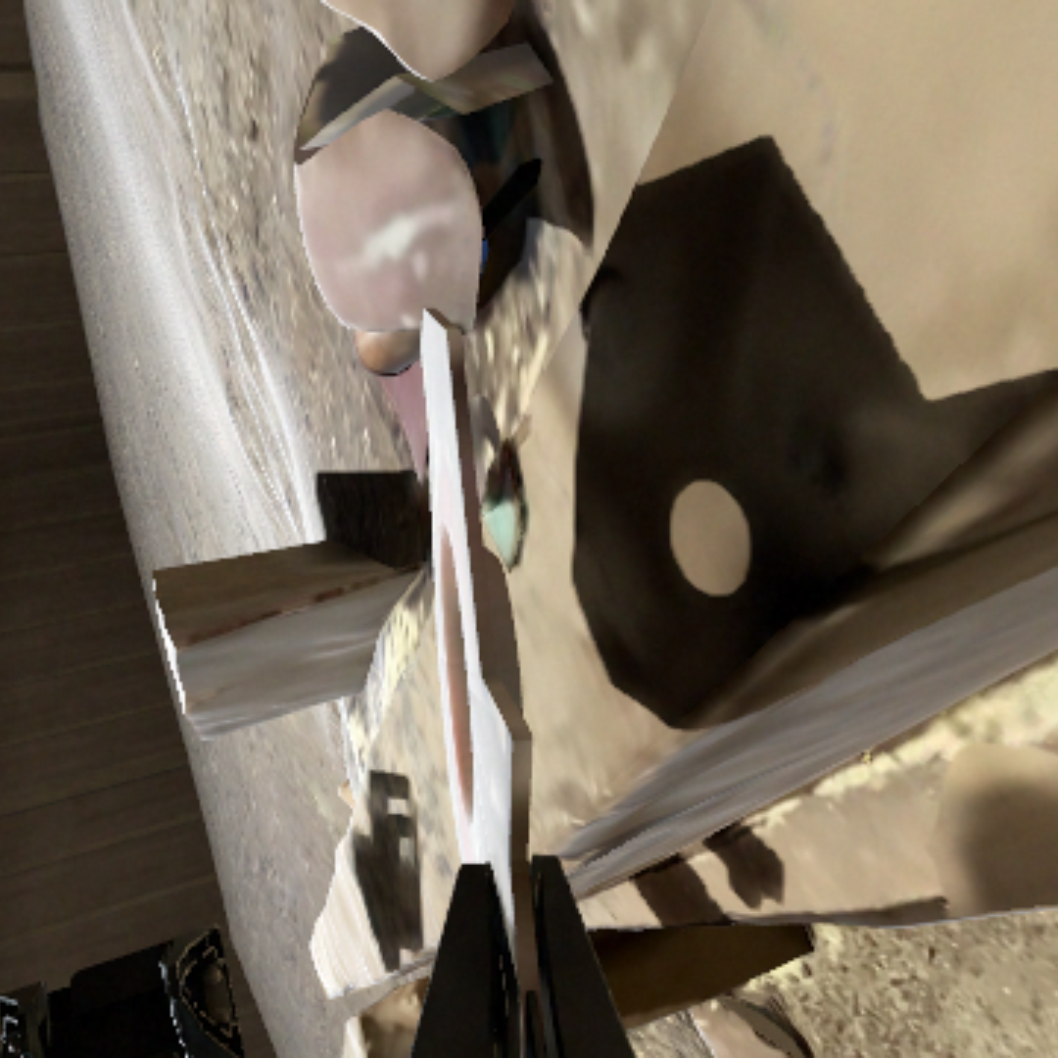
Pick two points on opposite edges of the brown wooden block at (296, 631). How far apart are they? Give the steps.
Actual size ≈ 10.8 cm
Edges: (282, 547), (310, 707)
Apparent size = √((310 − 282)² + (707 − 547)²) = 162 px
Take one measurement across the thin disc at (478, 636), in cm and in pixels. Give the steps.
Actual size ≈ 7.5 cm
Edges: (450, 323), (505, 931)
Apparent size = √((505 − 450)² + (931 − 323)²) = 610 px
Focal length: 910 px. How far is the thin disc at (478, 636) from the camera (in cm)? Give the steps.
Distance = focal length × actual size ÷ apparent size = 910 × 7.5 ÷ 610 = 11.2 cm
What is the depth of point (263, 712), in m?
0.576
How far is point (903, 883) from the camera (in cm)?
37.5
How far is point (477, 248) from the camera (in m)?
0.211
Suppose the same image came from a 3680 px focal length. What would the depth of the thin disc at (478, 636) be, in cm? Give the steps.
Distance = focal length × actual size ÷ apparent size = 3680 × 7.5 ÷ 610 = 45.2 cm
